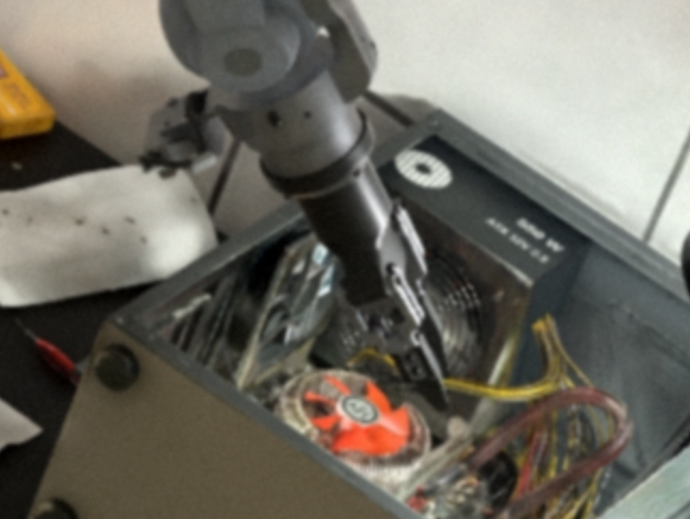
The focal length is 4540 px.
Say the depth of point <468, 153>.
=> 3.08m
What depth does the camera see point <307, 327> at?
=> 3.05m
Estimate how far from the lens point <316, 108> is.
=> 2.61m
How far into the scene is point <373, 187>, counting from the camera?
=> 2.67m
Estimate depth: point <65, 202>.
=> 3.17m
